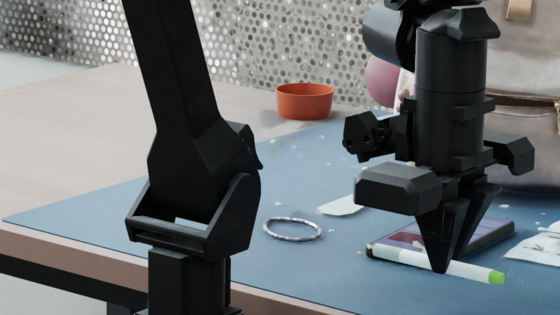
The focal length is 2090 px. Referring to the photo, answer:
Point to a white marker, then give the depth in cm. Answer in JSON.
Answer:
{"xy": [424, 258], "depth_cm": 172.1}

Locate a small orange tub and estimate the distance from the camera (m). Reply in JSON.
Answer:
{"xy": [313, 94], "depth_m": 2.429}

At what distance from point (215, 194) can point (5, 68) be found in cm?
125.1

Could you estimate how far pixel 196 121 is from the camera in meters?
1.587

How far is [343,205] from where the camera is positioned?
2026 mm

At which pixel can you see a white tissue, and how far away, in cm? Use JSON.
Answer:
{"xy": [525, 250], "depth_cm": 188.9}

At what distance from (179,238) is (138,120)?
30.60 inches

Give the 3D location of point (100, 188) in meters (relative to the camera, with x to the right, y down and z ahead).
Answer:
(-0.179, 0.031, 2.087)

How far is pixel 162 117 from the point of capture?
159.7cm

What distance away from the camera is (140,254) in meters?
1.872

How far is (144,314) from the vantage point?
5.384ft

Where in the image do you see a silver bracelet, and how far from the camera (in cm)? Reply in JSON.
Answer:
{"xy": [270, 220], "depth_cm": 197.2}

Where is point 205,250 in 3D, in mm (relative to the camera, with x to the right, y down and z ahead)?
(-56, 71, 1591)

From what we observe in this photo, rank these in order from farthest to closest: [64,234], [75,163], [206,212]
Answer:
[75,163] > [64,234] > [206,212]

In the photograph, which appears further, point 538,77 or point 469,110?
point 538,77

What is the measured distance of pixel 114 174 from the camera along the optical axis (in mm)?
2138

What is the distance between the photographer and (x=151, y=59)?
5.142ft

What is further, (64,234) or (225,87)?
(225,87)

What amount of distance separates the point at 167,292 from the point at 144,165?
1.860 feet

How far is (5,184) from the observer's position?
6.878 ft

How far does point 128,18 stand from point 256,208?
0.186m
